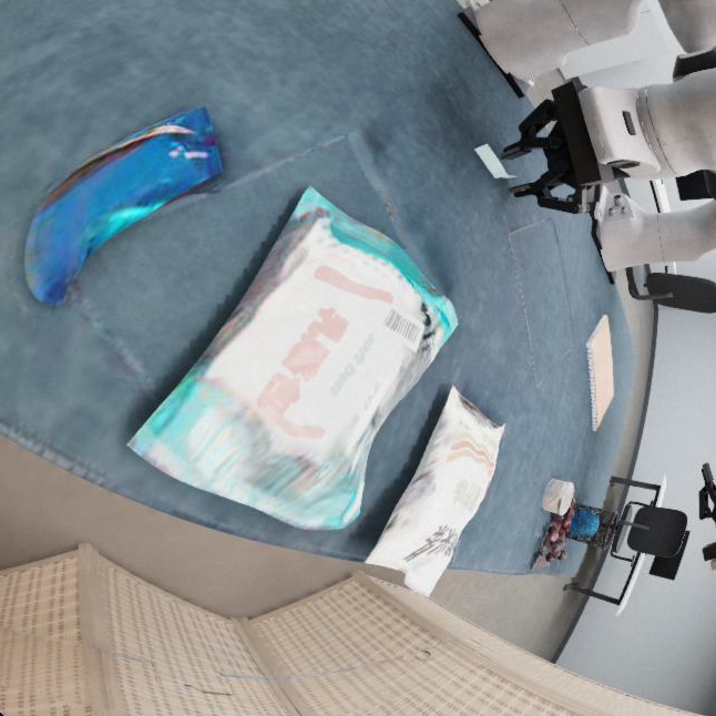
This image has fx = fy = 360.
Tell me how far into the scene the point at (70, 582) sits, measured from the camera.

roughly 54.1 centimeters

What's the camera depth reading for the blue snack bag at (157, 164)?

roughly 16.9 centimeters

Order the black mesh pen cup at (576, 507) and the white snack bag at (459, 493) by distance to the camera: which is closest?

the white snack bag

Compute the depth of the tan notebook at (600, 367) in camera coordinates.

roughly 63.1 centimeters

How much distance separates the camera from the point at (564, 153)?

roughly 29.2 centimeters

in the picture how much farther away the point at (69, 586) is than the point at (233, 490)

roughly 32.4 centimeters

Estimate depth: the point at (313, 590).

roughly 112.6 centimeters

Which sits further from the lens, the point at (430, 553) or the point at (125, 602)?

the point at (125, 602)

